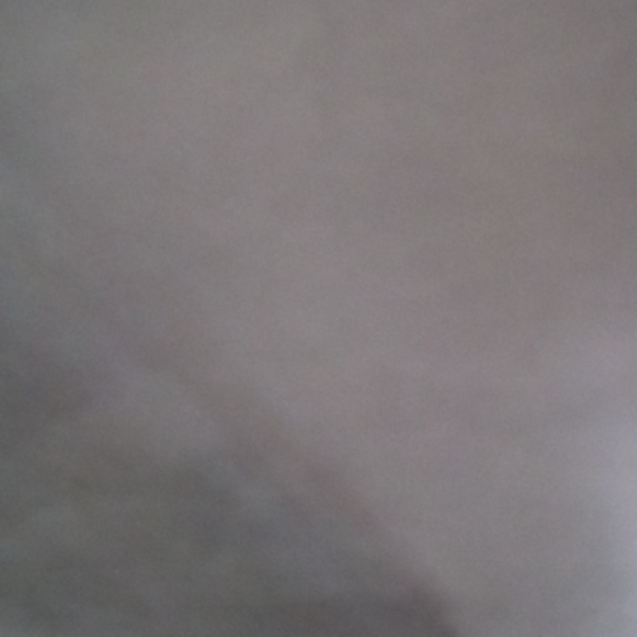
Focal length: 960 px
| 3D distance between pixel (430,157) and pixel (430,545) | 11.9 centimetres. |
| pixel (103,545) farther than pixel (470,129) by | 8.3 centimetres. |
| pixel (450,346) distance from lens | 20.3 centimetres. |
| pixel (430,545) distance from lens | 25.1 centimetres. |
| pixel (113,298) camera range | 19.4 centimetres. |
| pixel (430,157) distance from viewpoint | 17.1 centimetres. |
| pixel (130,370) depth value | 20.8 centimetres. |
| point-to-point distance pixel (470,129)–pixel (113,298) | 7.9 centimetres. |
